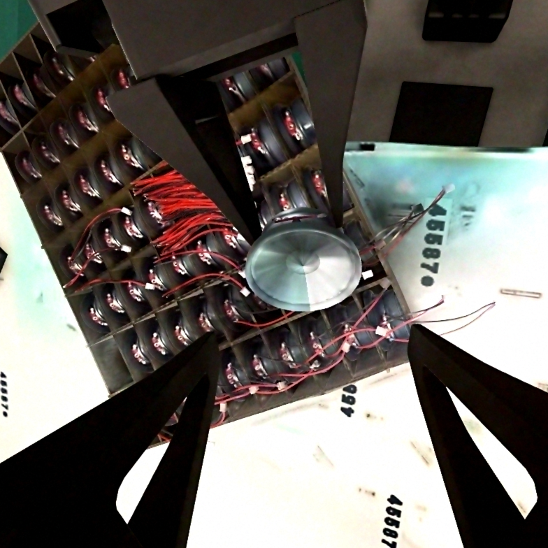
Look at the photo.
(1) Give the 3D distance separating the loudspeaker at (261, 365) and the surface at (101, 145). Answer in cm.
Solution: I'd say 27.7 centimeters.
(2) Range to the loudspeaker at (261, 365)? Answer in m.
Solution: Depth: 0.294 meters.
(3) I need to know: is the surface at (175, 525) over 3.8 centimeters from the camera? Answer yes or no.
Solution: yes
